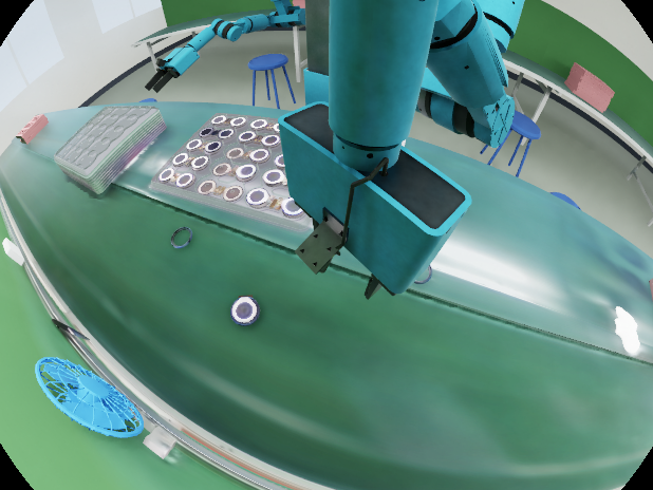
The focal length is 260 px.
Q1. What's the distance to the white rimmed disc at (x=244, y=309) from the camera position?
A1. 39.4 cm

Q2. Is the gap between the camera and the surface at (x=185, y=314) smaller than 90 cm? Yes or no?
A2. yes

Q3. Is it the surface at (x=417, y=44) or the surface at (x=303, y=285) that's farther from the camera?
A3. the surface at (x=303, y=285)

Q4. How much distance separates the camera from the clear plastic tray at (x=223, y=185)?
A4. 49.9 cm

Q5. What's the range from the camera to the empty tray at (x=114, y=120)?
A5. 60.0 cm

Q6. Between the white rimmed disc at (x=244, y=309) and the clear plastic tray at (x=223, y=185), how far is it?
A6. 26.0 cm

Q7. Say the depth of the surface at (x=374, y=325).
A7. 38.7 cm

